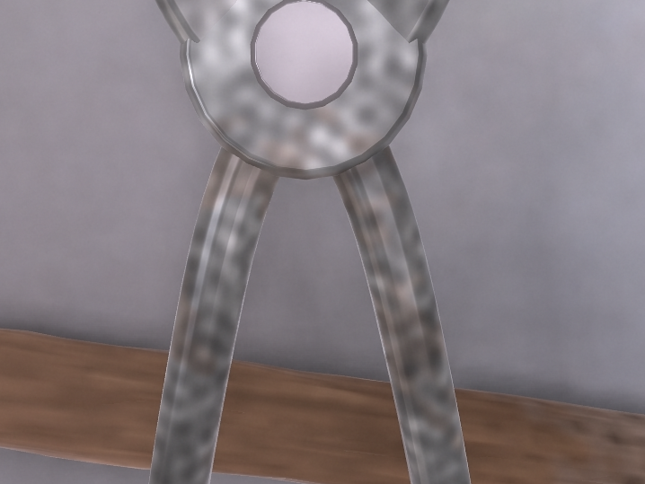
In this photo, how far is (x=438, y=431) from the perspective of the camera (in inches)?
2.44

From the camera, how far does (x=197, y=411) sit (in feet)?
0.199

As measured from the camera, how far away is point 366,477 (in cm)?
12.0

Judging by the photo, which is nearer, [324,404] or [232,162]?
[232,162]

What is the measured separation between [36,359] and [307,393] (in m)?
0.055

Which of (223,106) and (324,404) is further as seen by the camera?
(324,404)

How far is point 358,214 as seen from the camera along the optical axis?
0.057 meters

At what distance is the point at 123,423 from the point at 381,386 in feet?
0.177

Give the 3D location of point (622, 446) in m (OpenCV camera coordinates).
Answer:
(0.064, 0.044, 0.124)

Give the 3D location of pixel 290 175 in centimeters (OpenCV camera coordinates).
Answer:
(-0.3, -0.6, 5.6)

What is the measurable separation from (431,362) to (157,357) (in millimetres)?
80

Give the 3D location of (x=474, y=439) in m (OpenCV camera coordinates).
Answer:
(0.031, 0.041, 0.121)

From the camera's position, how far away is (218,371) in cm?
6.0

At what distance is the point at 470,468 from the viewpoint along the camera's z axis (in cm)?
11.9

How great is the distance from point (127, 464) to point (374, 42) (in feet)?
0.340

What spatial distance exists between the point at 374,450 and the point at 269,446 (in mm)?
21

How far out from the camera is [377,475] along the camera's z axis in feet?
0.392

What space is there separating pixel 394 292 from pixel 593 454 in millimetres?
90

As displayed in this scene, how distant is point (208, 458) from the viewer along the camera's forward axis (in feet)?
0.207

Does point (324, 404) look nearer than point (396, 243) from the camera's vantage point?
No

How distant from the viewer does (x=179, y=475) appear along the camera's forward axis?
0.062 metres
